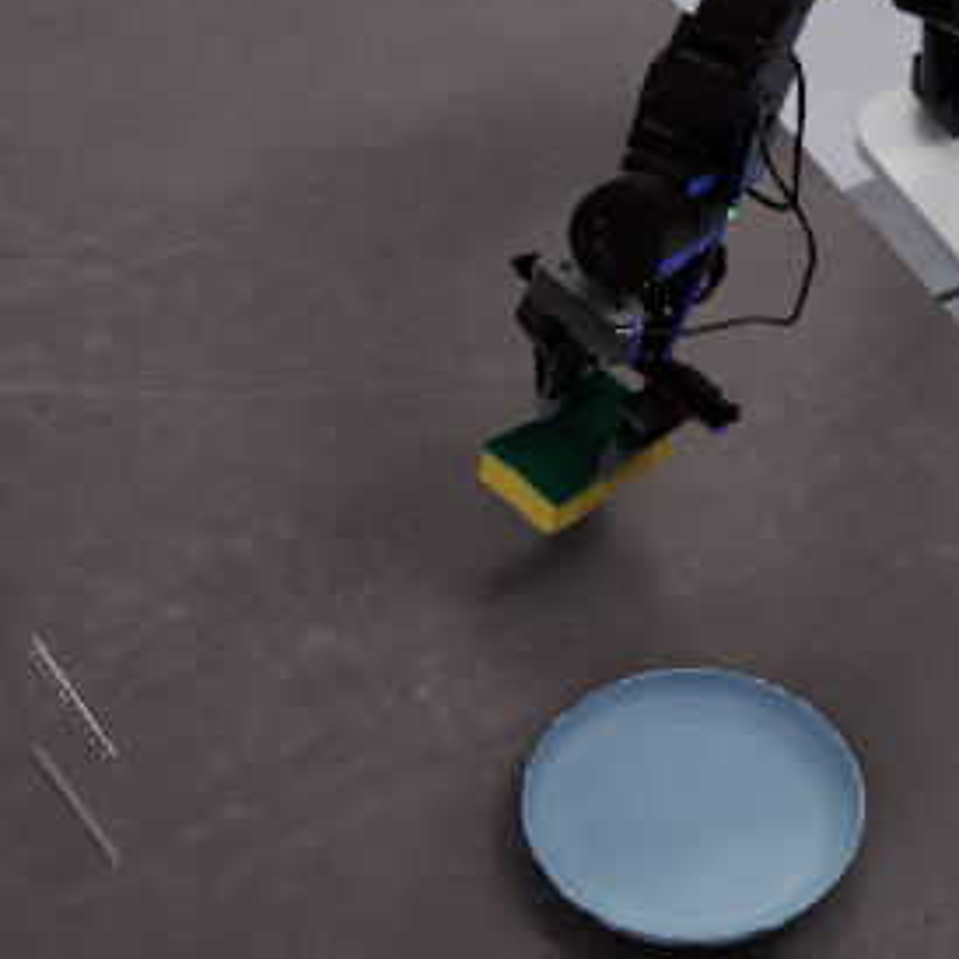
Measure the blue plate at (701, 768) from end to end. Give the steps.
True span ≈ 19.7 cm
Opposite edges: (522, 806), (864, 806)
Span in the image = 864 − 522 = 342 px
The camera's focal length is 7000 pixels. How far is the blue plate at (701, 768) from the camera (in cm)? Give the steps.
Depth = focal length × true span / span in the image = 7000 × 19.7 / 342 = 403.2 cm
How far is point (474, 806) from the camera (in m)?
4.055
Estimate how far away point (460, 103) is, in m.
4.446
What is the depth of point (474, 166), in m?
4.408
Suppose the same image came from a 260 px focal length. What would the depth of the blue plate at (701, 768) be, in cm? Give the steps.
Depth = focal length × true span / span in the image = 260 × 19.7 / 342 = 15.0 cm
